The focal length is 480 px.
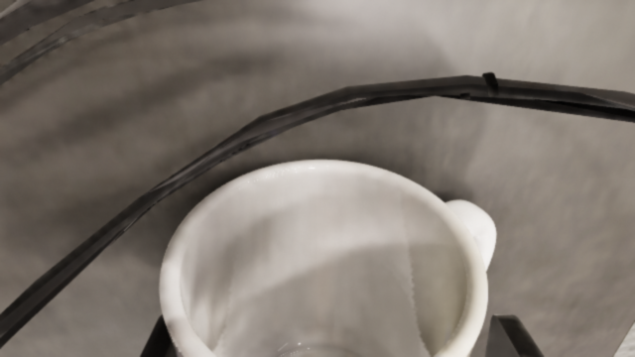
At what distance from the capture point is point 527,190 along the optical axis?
165mm

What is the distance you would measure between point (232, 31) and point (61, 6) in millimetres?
42

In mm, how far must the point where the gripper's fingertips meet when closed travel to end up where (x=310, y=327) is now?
40

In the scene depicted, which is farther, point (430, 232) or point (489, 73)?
point (430, 232)

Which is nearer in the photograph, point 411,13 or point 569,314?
point 411,13

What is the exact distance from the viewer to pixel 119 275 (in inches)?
6.43

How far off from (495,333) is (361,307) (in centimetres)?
5.3

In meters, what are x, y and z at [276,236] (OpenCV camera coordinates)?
(-0.013, 0.018, 0.153)

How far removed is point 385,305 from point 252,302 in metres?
0.04

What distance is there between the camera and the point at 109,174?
138 millimetres

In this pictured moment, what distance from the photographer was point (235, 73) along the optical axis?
0.12 meters

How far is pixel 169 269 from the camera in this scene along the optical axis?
0.11m

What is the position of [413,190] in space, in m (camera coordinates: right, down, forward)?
(0.026, 0.003, 0.133)

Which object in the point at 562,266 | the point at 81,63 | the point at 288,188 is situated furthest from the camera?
the point at 562,266

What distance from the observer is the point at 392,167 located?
0.15 metres

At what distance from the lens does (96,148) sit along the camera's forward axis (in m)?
0.13

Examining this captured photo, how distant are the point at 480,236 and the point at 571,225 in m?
0.05

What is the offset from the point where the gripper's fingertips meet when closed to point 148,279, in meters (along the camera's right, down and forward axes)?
(-0.064, -0.007, 0.015)

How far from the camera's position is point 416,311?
15.1cm

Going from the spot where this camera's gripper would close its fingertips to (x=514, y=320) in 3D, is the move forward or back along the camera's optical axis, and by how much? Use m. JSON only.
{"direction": "back", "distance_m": 0.022}

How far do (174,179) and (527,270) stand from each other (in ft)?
0.51

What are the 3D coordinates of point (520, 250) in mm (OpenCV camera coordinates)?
(77, 27, 184)

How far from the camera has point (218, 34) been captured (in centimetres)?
11.8

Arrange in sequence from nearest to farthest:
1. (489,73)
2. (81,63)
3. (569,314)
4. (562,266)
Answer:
(489,73) < (81,63) < (562,266) < (569,314)

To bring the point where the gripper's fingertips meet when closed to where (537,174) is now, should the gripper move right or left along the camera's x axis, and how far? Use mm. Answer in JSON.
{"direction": "right", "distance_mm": 67}

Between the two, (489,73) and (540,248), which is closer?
(489,73)

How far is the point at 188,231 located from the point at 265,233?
0.03 metres
